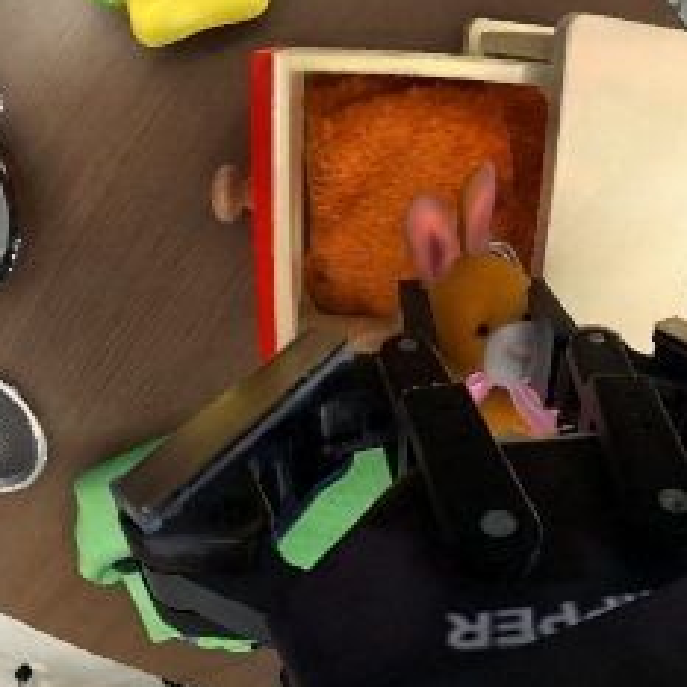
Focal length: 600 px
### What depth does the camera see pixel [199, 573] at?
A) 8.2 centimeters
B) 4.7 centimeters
A)

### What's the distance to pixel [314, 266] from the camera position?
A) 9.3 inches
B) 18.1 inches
A)

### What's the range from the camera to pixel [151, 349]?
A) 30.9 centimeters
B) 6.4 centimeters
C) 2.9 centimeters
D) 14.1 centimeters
A)

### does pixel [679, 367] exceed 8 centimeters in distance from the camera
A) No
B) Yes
B)

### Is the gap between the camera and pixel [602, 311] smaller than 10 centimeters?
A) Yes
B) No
B)

